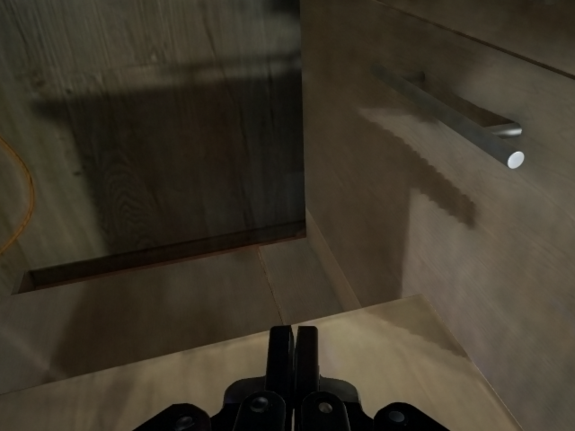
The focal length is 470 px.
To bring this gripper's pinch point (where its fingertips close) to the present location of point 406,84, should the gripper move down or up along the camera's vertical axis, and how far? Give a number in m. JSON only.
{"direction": "up", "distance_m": 0.151}

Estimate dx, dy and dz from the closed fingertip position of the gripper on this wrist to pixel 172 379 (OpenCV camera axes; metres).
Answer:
(-0.052, 0.021, 0.032)

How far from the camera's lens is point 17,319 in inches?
31.69

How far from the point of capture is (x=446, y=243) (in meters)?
0.406

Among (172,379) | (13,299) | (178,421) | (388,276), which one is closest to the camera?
(178,421)

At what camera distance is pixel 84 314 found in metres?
0.805

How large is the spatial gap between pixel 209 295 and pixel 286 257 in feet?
0.548

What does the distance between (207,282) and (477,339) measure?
0.565 meters

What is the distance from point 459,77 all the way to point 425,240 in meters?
0.160

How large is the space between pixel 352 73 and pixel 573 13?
329mm

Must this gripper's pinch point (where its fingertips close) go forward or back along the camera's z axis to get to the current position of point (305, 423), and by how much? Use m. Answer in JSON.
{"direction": "back", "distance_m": 0.054}

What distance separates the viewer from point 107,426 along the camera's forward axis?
183 millimetres

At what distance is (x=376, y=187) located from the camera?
0.540 m

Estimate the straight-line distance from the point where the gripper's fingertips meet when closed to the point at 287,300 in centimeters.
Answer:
64.7

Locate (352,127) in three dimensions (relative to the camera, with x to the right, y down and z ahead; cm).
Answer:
(8.2, -11.0, 58.5)

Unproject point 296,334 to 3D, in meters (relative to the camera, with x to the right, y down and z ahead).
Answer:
(0.004, 0.055, 0.217)

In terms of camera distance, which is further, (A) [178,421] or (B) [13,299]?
(B) [13,299]

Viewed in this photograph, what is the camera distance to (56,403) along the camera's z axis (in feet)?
0.634

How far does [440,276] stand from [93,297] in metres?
0.643

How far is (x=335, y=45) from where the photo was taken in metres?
0.594

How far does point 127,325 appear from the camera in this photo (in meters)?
0.779

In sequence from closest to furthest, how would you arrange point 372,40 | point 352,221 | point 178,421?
point 178,421 → point 372,40 → point 352,221

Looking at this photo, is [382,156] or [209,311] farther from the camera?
[209,311]

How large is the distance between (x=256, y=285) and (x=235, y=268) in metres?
0.064

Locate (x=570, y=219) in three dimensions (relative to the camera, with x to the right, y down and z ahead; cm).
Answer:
(16.2, 0.2, 26.3)

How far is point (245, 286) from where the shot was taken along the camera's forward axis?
0.843 m

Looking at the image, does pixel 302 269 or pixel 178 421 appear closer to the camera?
pixel 178 421
